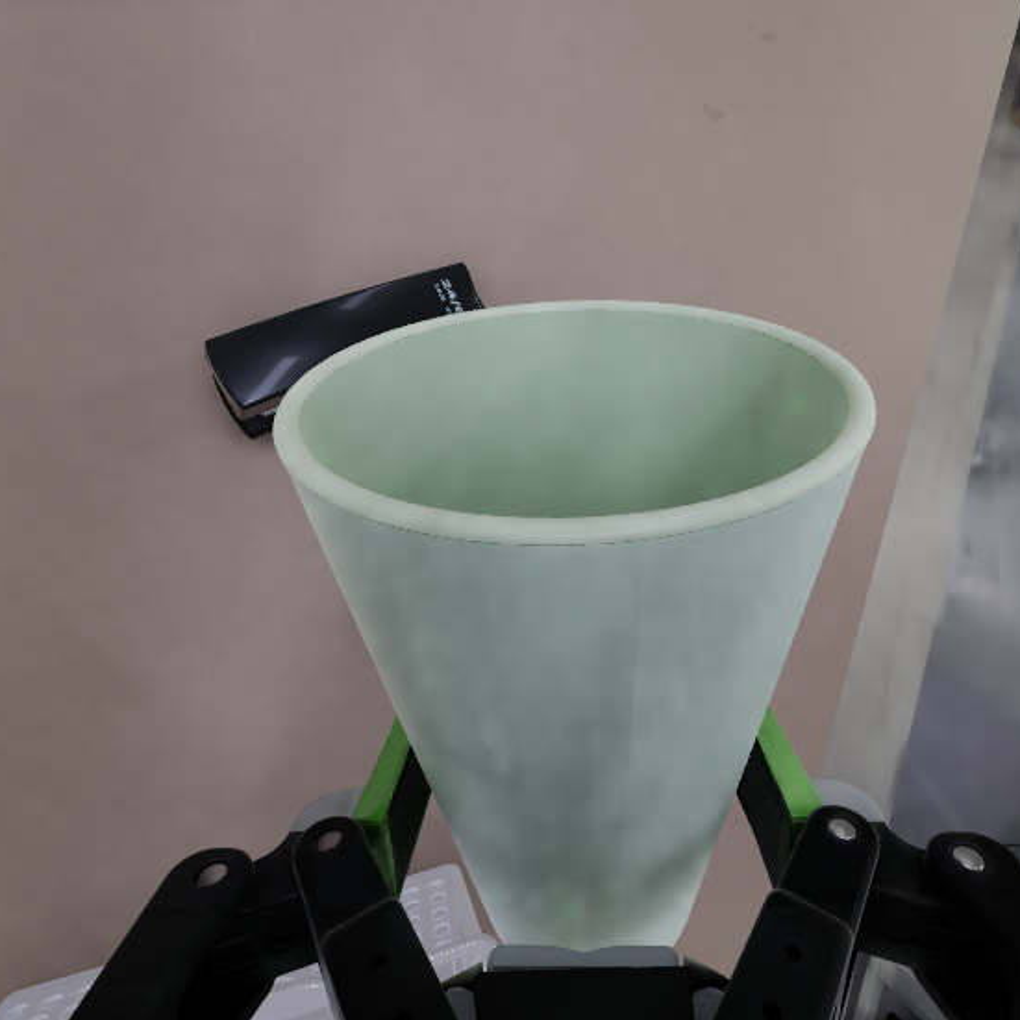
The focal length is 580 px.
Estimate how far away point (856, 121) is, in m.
0.35
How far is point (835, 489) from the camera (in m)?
0.07
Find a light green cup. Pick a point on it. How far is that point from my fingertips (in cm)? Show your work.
Where the fingertips would meet: at (581, 706), depth ~ 16.1 cm
Light green cup: at (643, 585), depth ~ 6.1 cm
Forward = object depth - fingertip depth = 6.1 - 16.1 = -10.0 cm
Right of the fingertips ~ 0.5 cm
Down from the fingertips ~ -4.2 cm
Distance = sqrt(forward**2 + right**2 + down**2) = sqrt((-10.0)**2 + 0.5**2 + (-4.2)**2) = 10.9 cm
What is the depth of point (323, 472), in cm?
6.7
